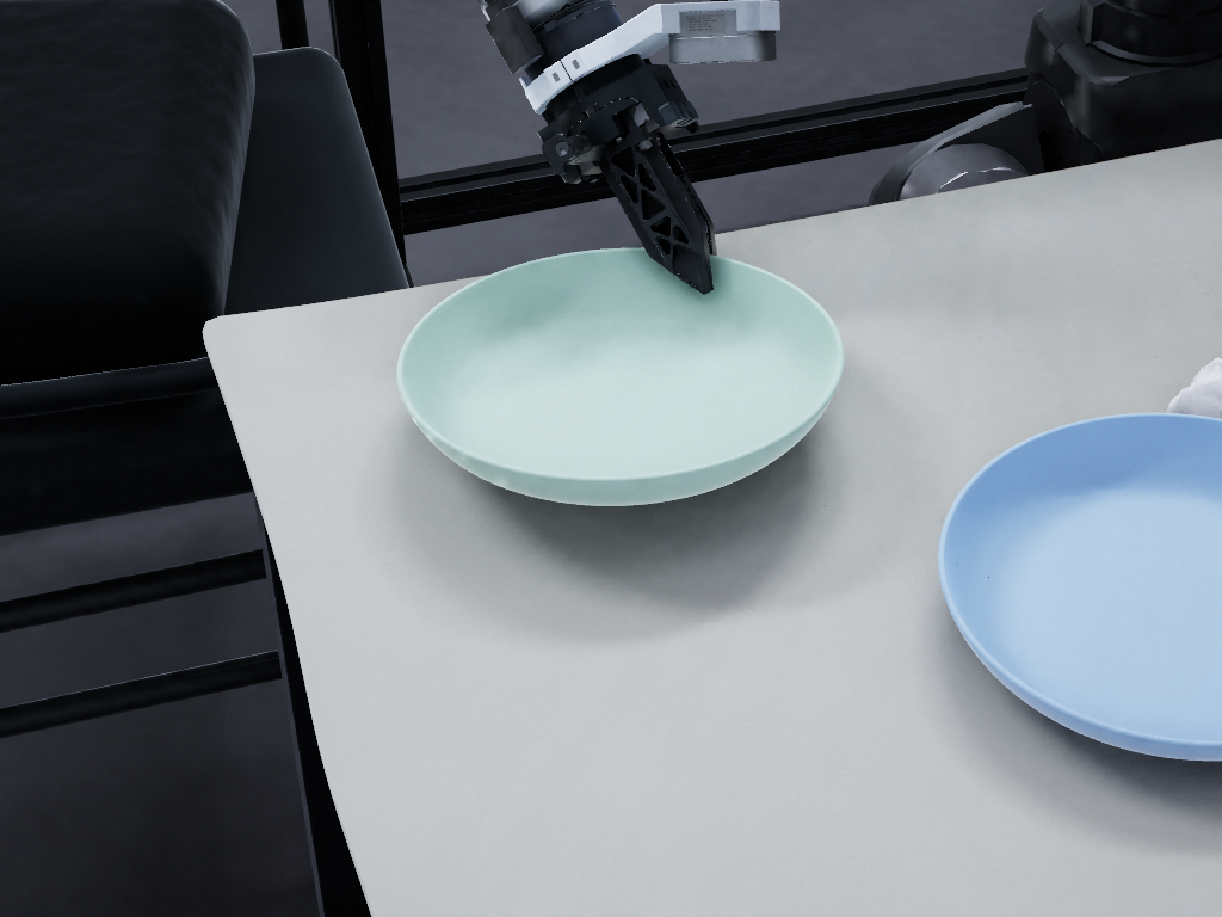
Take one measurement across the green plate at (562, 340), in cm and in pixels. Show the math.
Physical size ≈ 19.3 cm
Edges: (396, 377), (841, 377)
Size in pixels = 841 − 396 = 445 px
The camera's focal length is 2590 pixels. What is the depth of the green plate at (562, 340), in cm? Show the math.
Depth = focal length × physical size / size in pixels = 2590 × 19.3 / 445 = 112.3 cm
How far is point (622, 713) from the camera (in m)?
1.01
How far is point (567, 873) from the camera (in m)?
0.95
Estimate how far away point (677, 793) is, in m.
0.98
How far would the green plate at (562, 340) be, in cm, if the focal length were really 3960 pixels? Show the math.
Depth = focal length × physical size / size in pixels = 3960 × 19.3 / 445 = 171.7 cm
